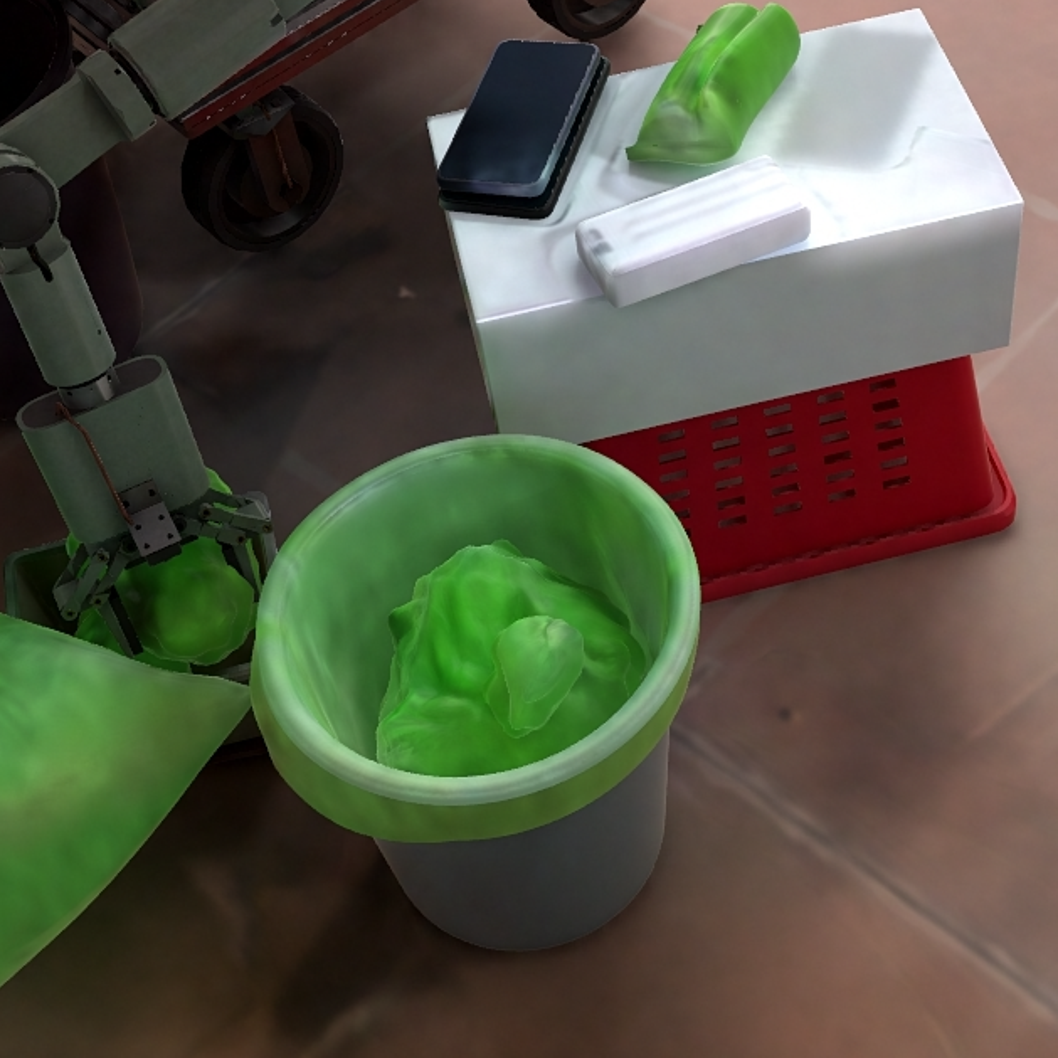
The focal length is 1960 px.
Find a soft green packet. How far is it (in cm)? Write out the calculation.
Position in the image: (742, 49)
Opposite edges: (675, 63), (756, 116)
Apparent span = √((756 - 675)² + (116 - 63)²) = 97 px
True span ≈ 6.4 cm
Distance = focal length · true span / apparent span = 1960 · 6.4 / 97 = 129.3 cm
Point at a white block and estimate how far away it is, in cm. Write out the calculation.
Position in the image: (678, 232)
Opposite edges: (587, 270), (798, 192)
Apparent span = √((798 - 587)² + (270 - 192)²) = 225 px
True span ≈ 14.0 cm
Distance = focal length · true span / apparent span = 1960 · 14.0 / 225 = 122.0 cm
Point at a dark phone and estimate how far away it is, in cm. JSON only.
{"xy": [547, 88], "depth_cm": 133.1}
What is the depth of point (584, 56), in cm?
134.7
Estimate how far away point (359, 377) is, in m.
1.675
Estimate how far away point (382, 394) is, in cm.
165.9
